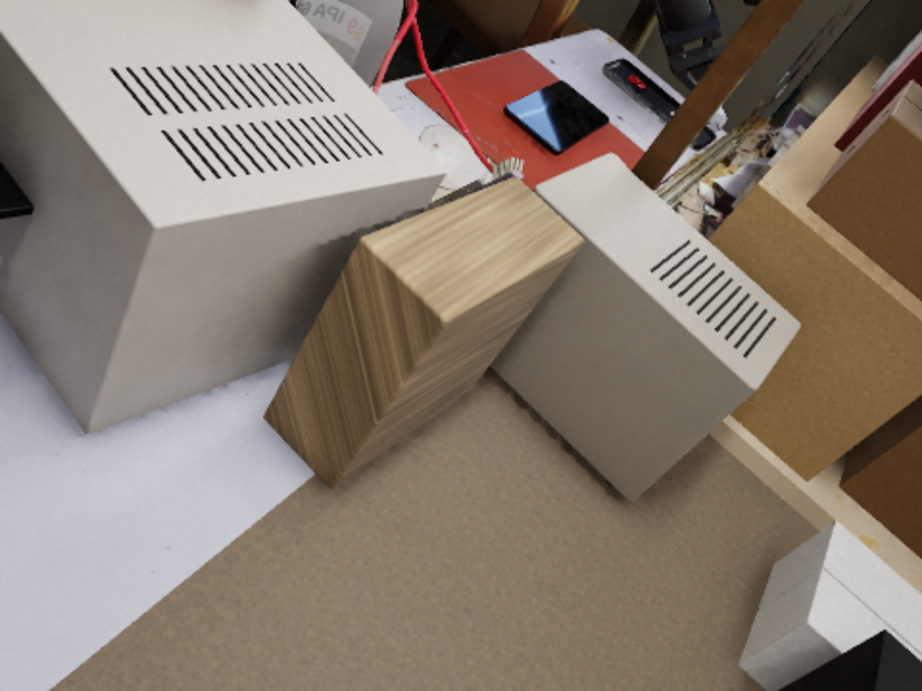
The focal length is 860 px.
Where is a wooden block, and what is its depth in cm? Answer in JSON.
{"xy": [342, 381], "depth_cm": 45.4}
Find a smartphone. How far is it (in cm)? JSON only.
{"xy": [550, 127], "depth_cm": 92.8}
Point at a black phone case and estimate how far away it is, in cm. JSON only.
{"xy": [657, 106], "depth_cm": 116.7}
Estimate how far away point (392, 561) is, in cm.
48.4
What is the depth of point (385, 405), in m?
0.444
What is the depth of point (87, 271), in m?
0.390
